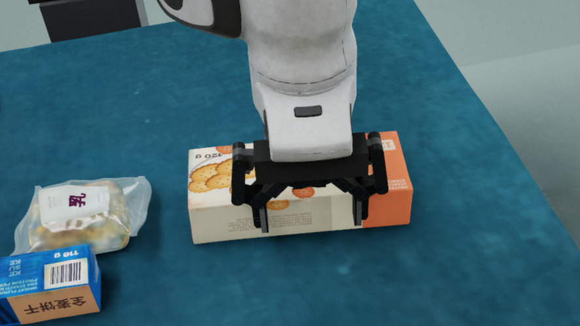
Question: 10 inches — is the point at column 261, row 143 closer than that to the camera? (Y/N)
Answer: N

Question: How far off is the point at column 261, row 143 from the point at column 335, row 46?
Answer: 3.8 inches

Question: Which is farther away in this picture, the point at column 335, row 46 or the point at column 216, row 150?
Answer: the point at column 216, row 150

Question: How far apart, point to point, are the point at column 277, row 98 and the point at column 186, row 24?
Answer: 3.7 inches

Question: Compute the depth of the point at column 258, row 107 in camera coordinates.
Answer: 25.1 inches

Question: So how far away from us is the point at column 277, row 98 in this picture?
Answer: 24.0 inches

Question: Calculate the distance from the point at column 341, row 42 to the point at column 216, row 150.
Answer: 10.6 inches

